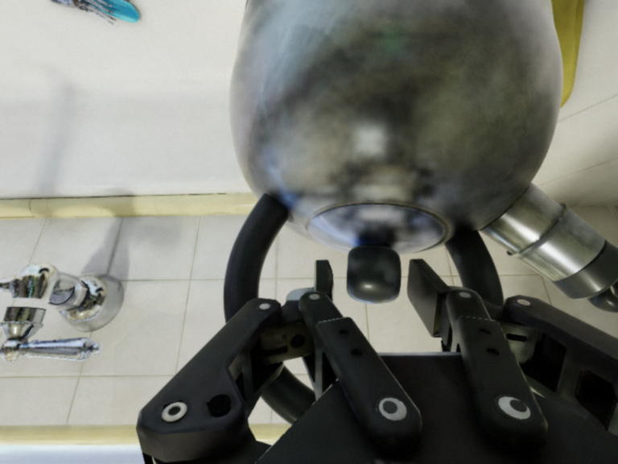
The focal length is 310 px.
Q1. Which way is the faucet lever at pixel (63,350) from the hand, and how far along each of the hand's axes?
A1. left 24.9 centimeters / down 11.2 centimeters / forward 8.0 centimeters

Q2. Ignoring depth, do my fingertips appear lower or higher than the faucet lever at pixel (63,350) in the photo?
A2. higher

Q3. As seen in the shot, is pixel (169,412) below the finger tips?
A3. yes

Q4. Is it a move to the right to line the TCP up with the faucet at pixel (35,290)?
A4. no

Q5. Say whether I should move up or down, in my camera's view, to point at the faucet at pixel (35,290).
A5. down

